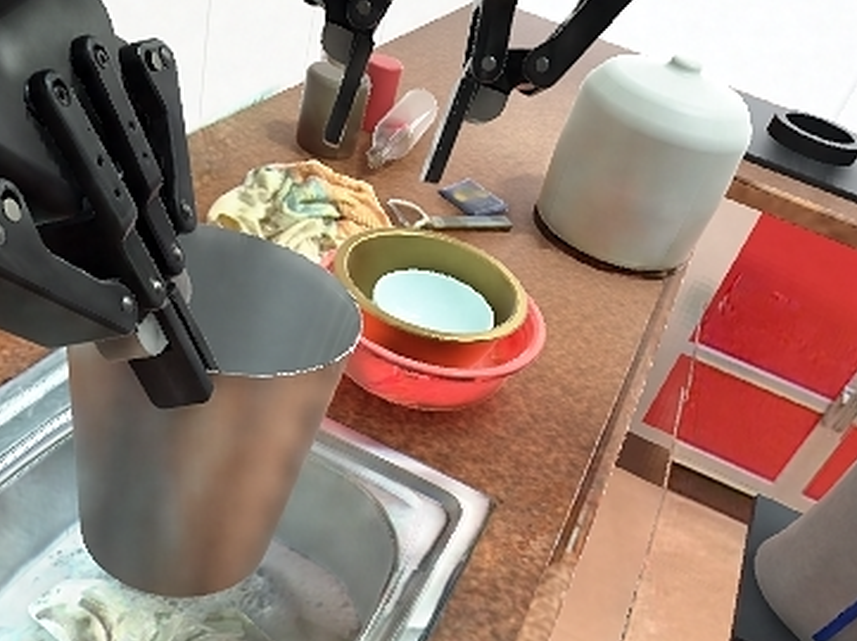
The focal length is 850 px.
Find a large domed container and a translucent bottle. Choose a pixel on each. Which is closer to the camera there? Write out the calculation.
Large domed container: pixel (625, 191), depth ≈ 105.4 cm
Translucent bottle: pixel (407, 131), depth ≈ 120.5 cm
Compare the depths: 105.4 < 120.5
Closer to the camera: large domed container
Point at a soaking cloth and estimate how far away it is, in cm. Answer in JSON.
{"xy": [110, 618], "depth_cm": 72.5}
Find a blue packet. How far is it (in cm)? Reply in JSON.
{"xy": [485, 205], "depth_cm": 117.8}
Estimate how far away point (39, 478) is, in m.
0.707
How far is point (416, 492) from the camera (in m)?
0.755
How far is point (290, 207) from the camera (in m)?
0.985
